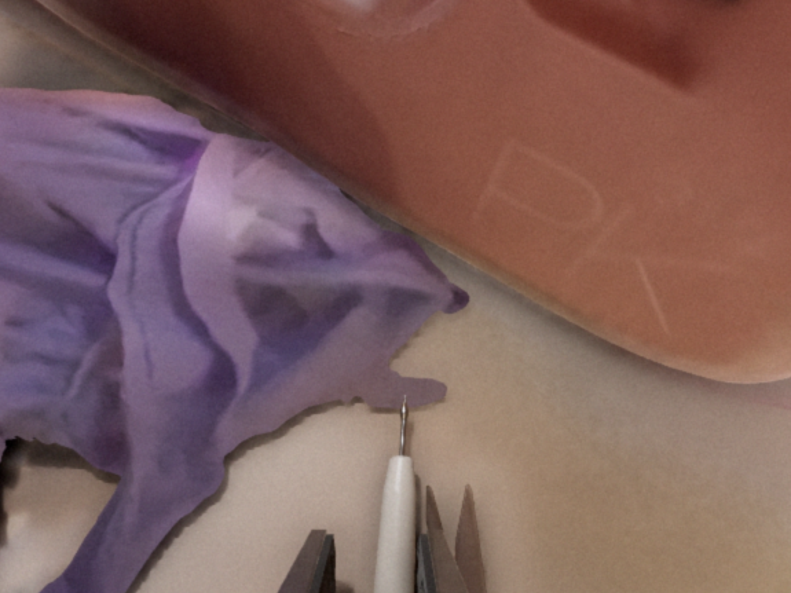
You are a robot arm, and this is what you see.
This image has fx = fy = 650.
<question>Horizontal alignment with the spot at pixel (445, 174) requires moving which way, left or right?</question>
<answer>Right</answer>
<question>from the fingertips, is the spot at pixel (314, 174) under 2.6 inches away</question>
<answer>No</answer>
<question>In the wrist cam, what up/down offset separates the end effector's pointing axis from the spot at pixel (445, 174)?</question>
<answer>Up: 4.3 inches</answer>
